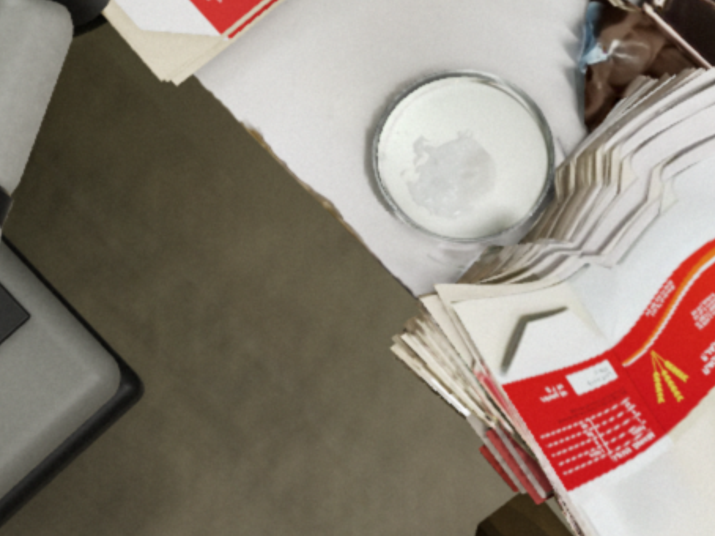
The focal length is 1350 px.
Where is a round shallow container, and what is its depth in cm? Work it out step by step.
Position in the image: (465, 183)
Endpoints: (400, 92), (526, 218)
Span in pixels = √((526 − 400)² + (218 − 92)²) = 178 px
Real span ≈ 14.7 cm
Depth = focal length × real span / span in pixels = 1350 × 14.7 / 178 = 111.5 cm
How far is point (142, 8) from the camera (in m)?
1.098
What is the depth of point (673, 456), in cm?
100.1
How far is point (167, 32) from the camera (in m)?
1.097
